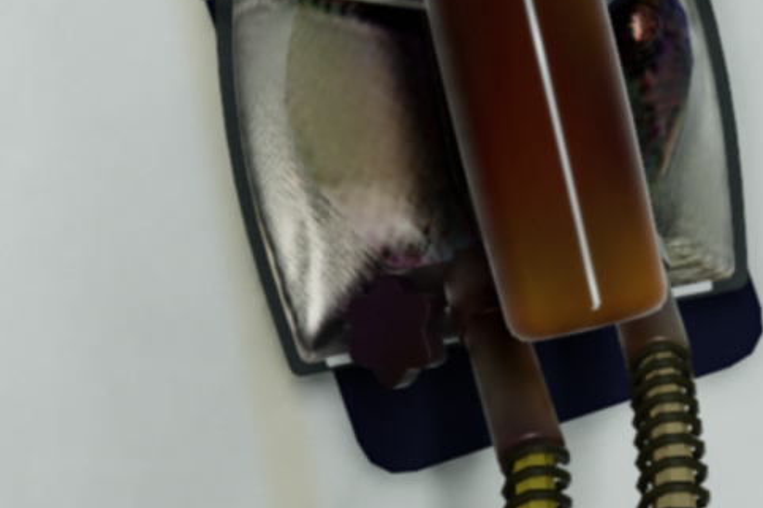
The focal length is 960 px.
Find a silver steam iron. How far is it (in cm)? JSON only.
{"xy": [436, 41], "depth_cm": 17.0}
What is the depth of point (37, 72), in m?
0.279
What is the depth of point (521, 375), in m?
0.188
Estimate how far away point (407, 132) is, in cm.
21.5
